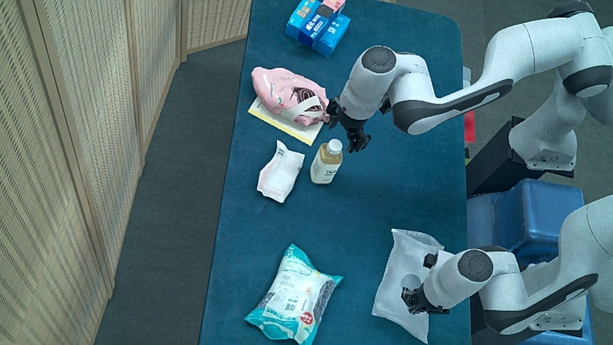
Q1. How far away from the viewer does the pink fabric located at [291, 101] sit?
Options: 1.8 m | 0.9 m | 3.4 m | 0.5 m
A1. 1.8 m

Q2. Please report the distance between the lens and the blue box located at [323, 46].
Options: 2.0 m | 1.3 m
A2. 2.0 m

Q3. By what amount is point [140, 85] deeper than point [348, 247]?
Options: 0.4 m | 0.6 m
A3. 0.4 m

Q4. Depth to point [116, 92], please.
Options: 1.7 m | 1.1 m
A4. 1.7 m

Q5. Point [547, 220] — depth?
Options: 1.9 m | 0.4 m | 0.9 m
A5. 1.9 m

